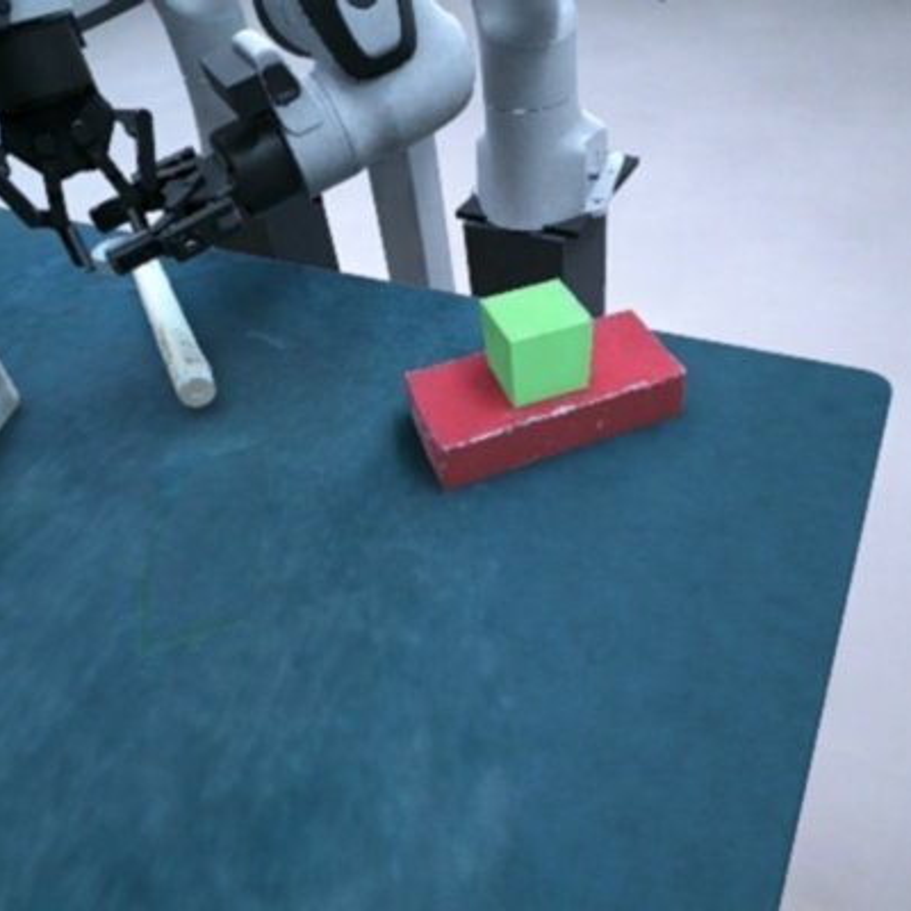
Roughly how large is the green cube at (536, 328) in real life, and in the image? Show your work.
Actual size ≈ 9.7 cm
Endpoints: (526, 287), (555, 396)
Size in pixels = √((555 - 526)² + (396 - 287)²) = 113 px
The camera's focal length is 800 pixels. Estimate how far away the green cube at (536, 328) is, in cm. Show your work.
Depth = focal length × actual size / size in pixels = 800 × 9.7 / 113 = 68.7 cm
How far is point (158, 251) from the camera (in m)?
0.614
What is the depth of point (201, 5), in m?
1.063
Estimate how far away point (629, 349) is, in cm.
72.4
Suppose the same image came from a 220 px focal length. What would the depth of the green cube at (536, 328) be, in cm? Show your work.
Depth = focal length × actual size / size in pixels = 220 × 9.7 / 113 = 18.9 cm
